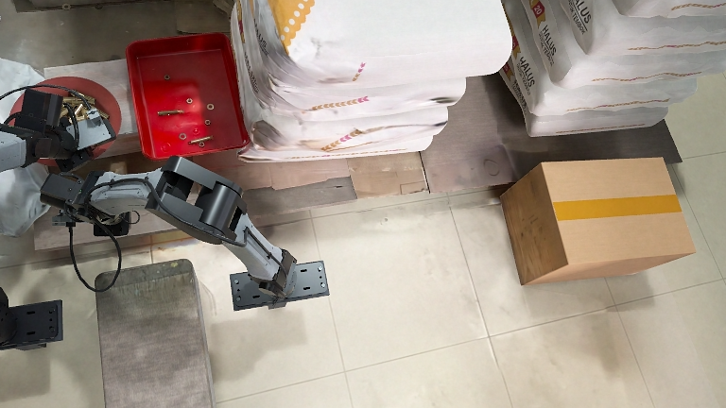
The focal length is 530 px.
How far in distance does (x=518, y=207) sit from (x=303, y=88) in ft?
2.487

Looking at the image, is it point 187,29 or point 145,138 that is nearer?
point 145,138

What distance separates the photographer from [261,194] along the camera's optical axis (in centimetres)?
136.1

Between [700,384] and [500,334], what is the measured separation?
616 mm

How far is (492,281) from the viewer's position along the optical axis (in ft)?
4.901

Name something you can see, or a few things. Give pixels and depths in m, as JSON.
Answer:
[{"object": "brown cardboard carton", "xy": [568, 214], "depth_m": 1.333}, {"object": "red tray", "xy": [197, 80], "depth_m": 1.318}]

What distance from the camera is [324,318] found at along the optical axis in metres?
1.361

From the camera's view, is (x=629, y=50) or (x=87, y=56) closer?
(x=629, y=50)

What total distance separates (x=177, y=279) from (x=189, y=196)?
9.99 inches

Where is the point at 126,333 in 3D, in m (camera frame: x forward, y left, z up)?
(1.083, 0.483, -0.265)

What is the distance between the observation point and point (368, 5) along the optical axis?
988 millimetres

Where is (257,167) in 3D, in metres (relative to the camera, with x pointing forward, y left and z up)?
(1.379, 0.274, 0.095)

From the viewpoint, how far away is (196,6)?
4.971ft

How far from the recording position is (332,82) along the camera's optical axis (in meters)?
1.013

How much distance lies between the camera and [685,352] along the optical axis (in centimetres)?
154.2

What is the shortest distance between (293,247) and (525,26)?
2.780ft

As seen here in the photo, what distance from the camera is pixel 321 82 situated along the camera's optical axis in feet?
3.304

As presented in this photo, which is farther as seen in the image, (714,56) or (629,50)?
(714,56)
